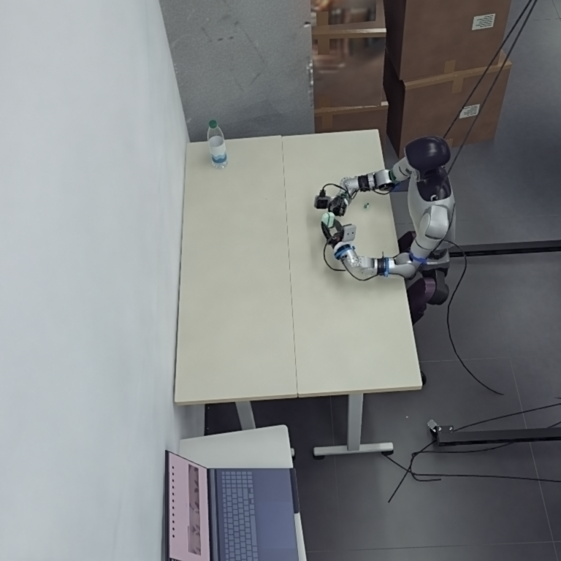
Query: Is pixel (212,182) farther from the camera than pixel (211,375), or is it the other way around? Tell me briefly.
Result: My answer is pixel (212,182).
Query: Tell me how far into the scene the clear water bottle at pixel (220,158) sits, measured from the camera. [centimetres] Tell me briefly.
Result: Around 292 centimeters.
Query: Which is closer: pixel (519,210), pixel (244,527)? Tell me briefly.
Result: I'd say pixel (244,527).
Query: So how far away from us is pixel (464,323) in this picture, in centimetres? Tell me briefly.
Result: Somewhere near 337 centimeters.
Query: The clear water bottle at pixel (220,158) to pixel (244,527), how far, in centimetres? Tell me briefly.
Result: Straight line: 141 centimeters.
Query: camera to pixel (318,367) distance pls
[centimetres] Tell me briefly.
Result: Around 242 centimeters.
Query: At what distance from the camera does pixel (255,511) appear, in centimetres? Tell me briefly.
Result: Depth: 229 centimeters.
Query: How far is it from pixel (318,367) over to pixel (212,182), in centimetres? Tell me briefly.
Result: 94 centimeters
